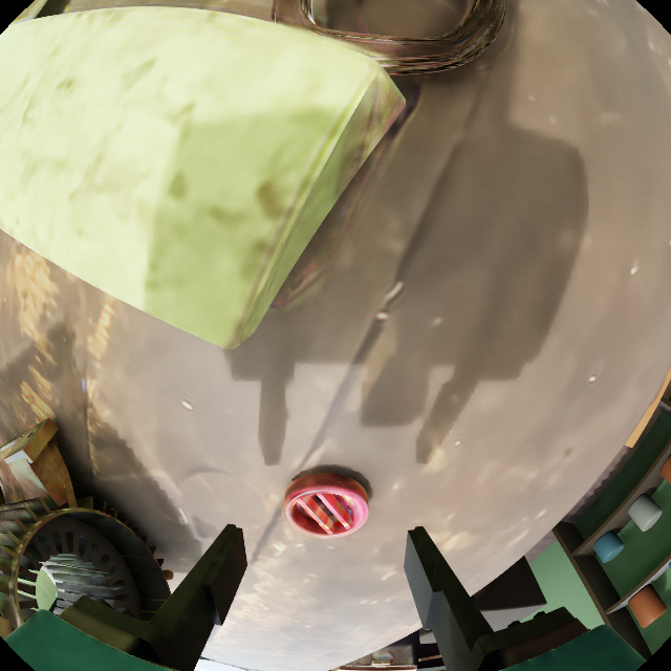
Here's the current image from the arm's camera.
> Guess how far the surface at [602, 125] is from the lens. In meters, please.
0.09 m or so.
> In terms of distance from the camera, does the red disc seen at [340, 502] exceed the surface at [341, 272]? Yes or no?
Yes.
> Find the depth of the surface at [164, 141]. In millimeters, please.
Somewhere near 66 mm.
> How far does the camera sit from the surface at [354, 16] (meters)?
Depth: 0.08 m.
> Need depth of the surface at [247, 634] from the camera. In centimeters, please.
Around 25 cm.
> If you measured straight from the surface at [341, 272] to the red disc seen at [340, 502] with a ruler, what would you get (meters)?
About 0.12 m apart.
